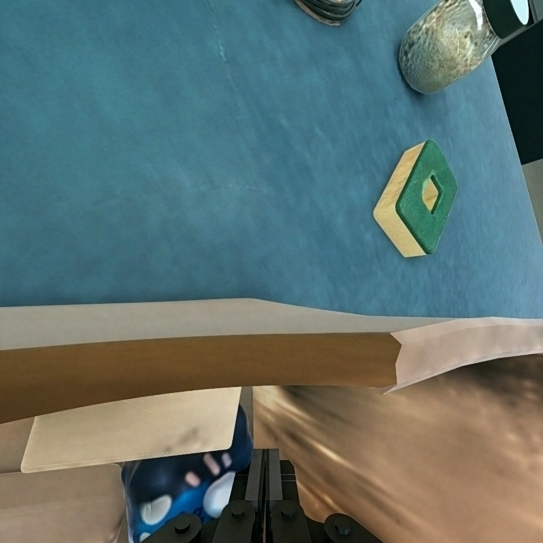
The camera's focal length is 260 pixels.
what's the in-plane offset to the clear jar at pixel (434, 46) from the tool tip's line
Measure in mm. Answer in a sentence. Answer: Correction is 169 millimetres to the right and 342 millimetres up.
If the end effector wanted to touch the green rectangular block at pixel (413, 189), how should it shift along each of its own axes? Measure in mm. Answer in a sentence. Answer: In the end effector's own frame, reaching the green rectangular block at pixel (413, 189) takes a move of 140 millimetres to the right, 191 millimetres up and 105 millimetres forward.
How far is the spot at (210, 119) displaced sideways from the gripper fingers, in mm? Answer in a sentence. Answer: It comes to 39 millimetres to the left.
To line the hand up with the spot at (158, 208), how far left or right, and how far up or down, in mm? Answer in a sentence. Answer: It needs 65 millimetres to the left and 142 millimetres up.
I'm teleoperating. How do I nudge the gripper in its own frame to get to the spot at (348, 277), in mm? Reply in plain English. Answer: About 73 millimetres to the right, 105 millimetres up and 99 millimetres forward.
